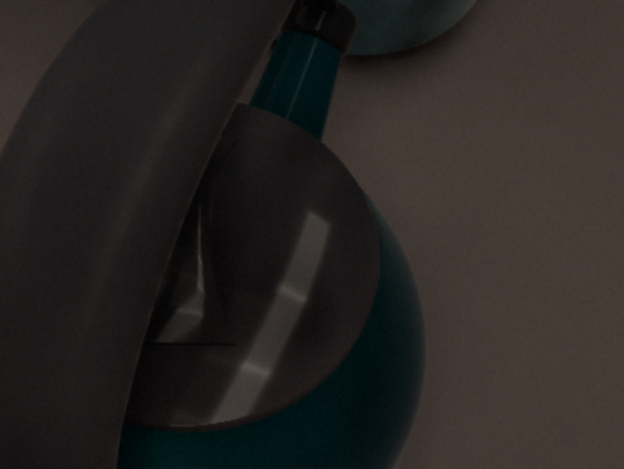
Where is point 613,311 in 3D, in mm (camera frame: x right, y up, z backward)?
(99, -27, -211)

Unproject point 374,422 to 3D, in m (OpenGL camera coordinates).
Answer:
(0.013, -0.040, -0.125)

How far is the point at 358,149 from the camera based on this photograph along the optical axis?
0.765 ft

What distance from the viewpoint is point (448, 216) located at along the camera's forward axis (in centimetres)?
22.3

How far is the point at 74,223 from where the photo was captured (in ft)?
0.201

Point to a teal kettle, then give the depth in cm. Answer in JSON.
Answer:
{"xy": [124, 143], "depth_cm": 6.3}

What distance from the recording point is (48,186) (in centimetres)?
6.2

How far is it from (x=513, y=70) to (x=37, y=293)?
23.7cm

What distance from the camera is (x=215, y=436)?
10.5cm

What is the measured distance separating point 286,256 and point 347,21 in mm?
75

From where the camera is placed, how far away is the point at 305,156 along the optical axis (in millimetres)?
129

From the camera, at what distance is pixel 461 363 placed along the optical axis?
194mm

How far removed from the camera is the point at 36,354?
0.062 metres

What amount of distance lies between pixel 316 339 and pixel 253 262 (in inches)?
0.71
